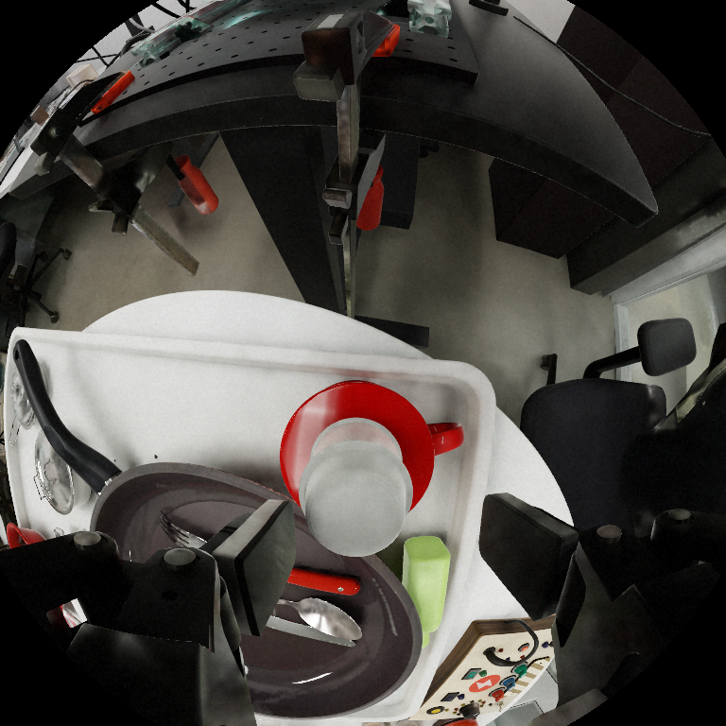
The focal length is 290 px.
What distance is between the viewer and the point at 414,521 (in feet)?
0.685

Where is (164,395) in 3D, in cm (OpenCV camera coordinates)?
(-18.0, 3.0, 21.6)

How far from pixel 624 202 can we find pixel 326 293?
527 mm

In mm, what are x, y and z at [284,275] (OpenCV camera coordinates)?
(-291, -323, 998)

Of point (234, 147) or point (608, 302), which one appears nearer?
point (234, 147)

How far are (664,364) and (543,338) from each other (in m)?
0.734

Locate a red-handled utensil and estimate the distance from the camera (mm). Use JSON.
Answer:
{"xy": [336, 621], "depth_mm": 180}

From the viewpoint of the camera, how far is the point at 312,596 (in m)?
0.193

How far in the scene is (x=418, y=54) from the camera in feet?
0.287

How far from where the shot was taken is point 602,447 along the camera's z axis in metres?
0.486

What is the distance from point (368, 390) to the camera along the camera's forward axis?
0.472 ft

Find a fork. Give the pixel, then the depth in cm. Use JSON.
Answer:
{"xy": [334, 581], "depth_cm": 18.6}

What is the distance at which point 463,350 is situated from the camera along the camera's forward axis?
97.7 cm

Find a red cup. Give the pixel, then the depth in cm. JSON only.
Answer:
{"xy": [412, 431], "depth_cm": 14.2}

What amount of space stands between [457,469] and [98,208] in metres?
0.355

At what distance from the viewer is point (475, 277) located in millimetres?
1012

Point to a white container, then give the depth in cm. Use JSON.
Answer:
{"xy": [348, 515], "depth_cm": 6.8}

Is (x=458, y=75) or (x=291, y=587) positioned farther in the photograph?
(x=291, y=587)

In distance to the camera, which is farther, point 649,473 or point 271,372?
point 649,473

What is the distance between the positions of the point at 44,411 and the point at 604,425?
0.919m

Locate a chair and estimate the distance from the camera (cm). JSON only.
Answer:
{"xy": [55, 316], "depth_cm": 91.6}

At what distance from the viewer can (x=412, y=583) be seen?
16.5cm
